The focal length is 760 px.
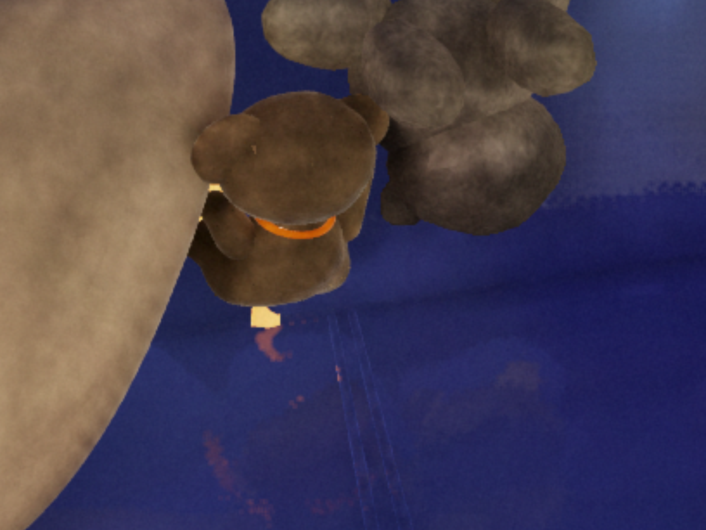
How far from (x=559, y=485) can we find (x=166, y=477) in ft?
0.268

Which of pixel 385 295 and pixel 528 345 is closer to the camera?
pixel 528 345

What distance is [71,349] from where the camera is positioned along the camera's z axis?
0.473 feet

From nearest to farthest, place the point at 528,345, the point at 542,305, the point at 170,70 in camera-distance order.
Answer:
the point at 170,70
the point at 528,345
the point at 542,305

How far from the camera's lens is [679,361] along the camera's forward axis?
0.588 feet

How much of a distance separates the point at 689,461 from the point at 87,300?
0.390ft

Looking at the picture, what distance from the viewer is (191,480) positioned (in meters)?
0.163

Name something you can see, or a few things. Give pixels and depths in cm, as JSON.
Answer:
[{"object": "grey-brown plush toy", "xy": [511, 156], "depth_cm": 18.1}, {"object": "brown plush toy", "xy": [265, 168], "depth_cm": 16.2}]

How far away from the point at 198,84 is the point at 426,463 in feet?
0.295

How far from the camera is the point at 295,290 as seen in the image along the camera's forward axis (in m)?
0.186

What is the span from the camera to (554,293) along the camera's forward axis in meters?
0.225

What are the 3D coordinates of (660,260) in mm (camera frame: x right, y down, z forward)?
(100, -2, 234)

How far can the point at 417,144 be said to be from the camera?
7.32 inches

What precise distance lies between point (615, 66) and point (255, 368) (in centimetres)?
13.2

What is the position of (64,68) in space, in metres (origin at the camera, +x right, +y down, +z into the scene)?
(-0.050, -0.035, 0.152)

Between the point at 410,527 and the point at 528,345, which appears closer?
the point at 410,527

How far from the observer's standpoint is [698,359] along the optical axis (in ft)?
0.586

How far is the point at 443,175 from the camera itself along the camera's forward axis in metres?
0.182
